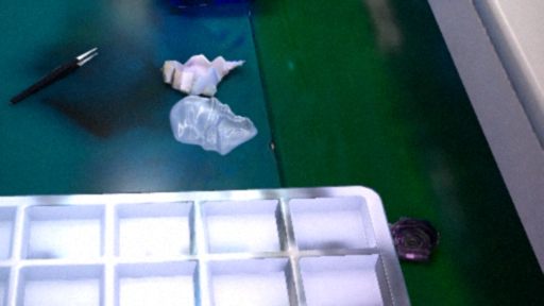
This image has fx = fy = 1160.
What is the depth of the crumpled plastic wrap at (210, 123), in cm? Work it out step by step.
Real span ≈ 9.0 cm
Opposite edges: (170, 111), (252, 137)
Span in the image = √((252 − 170)² + (137 − 111)²) = 86 px
Distance from the camera = focal length × real span ÷ span in the image = 1160 × 9.0 ÷ 86 = 121.4 cm
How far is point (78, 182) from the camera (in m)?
1.088
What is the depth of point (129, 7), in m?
1.331
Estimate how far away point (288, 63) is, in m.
1.254
